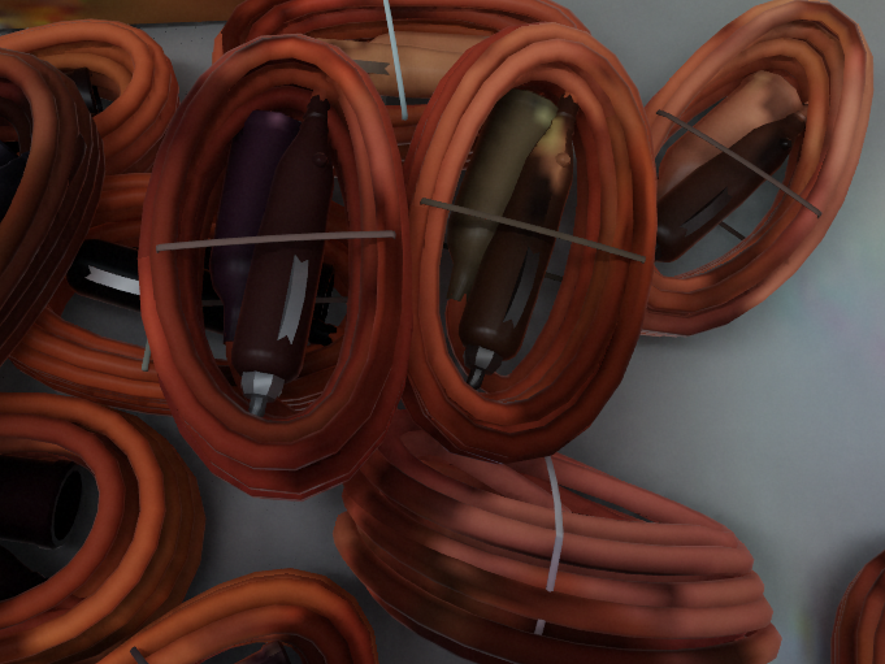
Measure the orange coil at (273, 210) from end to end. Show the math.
Real span ≈ 13.7 cm
Edge pixels: (270, 35), (279, 500)
Apparent span = √((279 - 270)² + (500 - 35)²) = 465 px
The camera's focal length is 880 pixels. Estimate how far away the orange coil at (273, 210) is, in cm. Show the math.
Distance = focal length × real span / apparent span = 880 × 13.7 / 465 = 25.9 cm
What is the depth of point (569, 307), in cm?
28.9
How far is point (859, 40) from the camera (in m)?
0.33
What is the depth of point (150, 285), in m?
0.24
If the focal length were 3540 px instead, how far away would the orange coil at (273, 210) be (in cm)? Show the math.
Distance = focal length × real span / apparent span = 3540 × 13.7 / 465 = 104.3 cm
